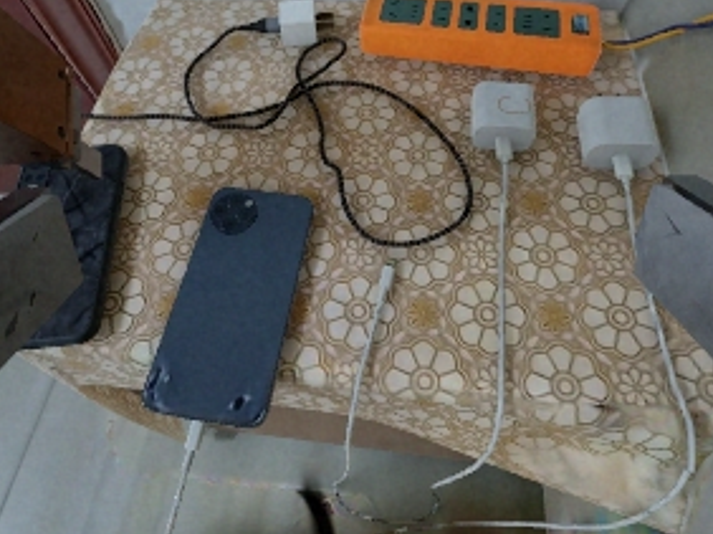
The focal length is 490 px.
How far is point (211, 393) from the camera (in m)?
0.269
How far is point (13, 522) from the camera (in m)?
0.655
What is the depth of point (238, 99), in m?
0.392
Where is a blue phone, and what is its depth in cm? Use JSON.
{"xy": [211, 353], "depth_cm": 28.0}
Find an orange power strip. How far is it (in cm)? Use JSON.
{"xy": [519, 24], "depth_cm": 38.6}
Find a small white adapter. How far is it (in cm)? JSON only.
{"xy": [294, 31], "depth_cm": 40.6}
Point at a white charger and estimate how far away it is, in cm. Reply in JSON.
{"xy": [615, 130], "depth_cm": 32.3}
